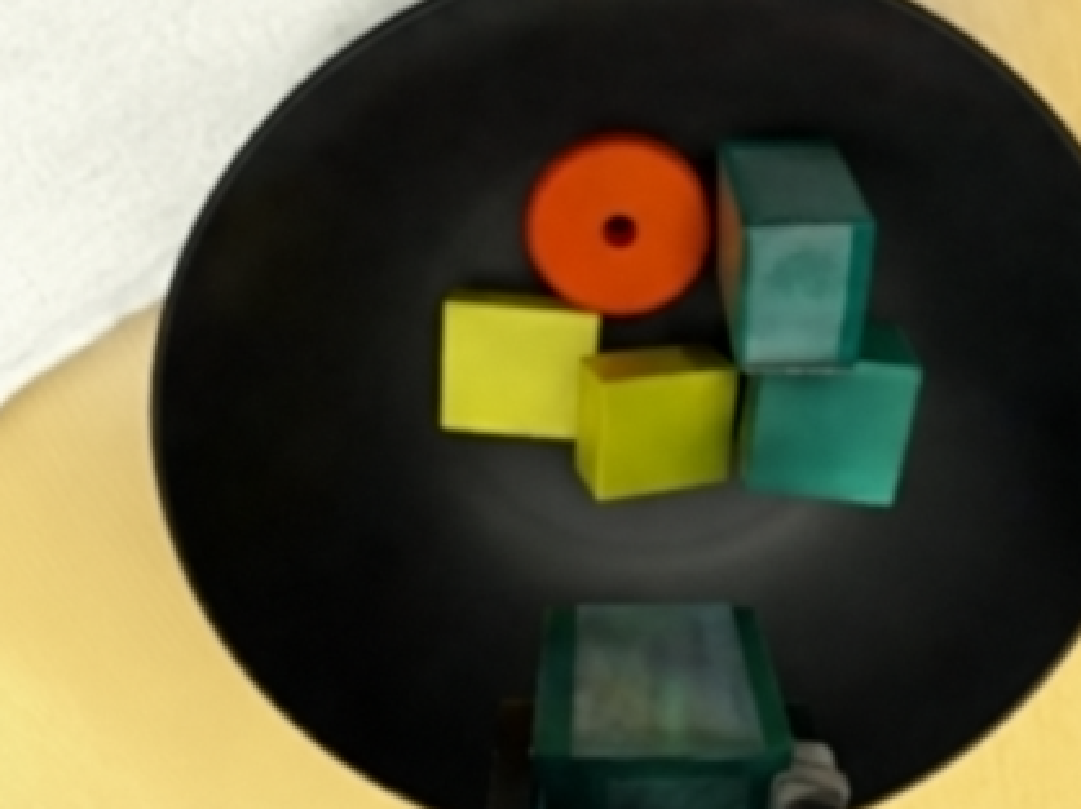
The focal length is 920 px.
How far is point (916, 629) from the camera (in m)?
0.189
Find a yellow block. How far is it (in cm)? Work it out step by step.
Location: (528, 386)
Edges: (512, 433), (523, 295)
Span in pixels = √((523 - 512)² + (433 - 295)²) = 138 px
Physical span ≈ 3.0 cm
Depth = focal length × physical span / span in pixels = 920 × 3.0 / 138 = 20.0 cm
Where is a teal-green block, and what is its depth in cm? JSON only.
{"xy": [782, 308], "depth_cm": 15.6}
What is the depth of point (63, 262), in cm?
19.3
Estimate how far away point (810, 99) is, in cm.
16.6
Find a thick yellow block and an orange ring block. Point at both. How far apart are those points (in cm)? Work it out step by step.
Thick yellow block: pixel (650, 438), depth ≈ 18.3 cm
Orange ring block: pixel (575, 208), depth ≈ 17.5 cm
Offset in the image plane ≈ 4.7 cm
Depth offset = 18.3 - 17.5 = 0.8 cm
Total distance = √(offset in the image plane² + depth offset²) = √(4.7² + 0.8²) = 4.8 cm
